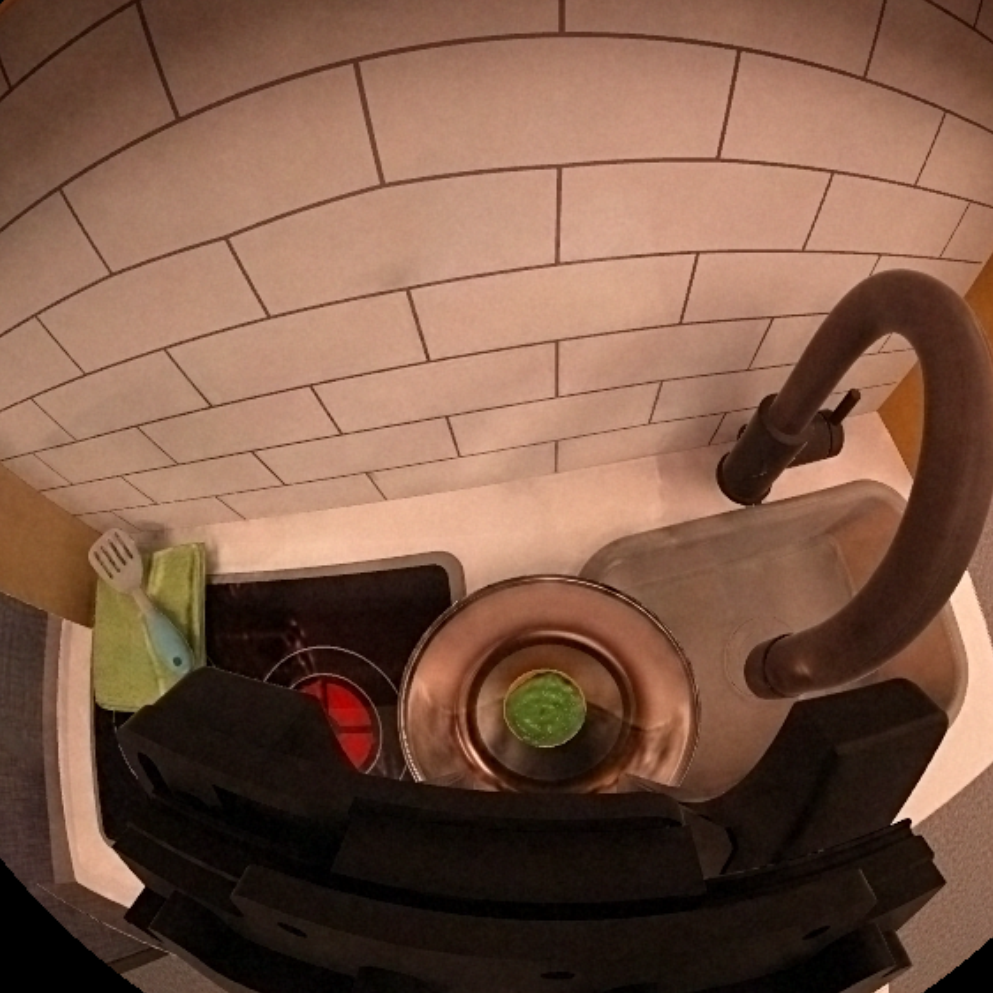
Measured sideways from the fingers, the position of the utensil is 26.2 centimeters left.
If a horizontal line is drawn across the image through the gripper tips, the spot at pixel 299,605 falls above it.
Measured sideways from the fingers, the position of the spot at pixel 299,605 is 13.7 centimeters left.
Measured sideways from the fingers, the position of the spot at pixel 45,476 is 30.4 centimeters left.
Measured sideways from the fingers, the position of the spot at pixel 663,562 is 6.7 centimeters right.
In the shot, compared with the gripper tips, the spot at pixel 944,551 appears higher.
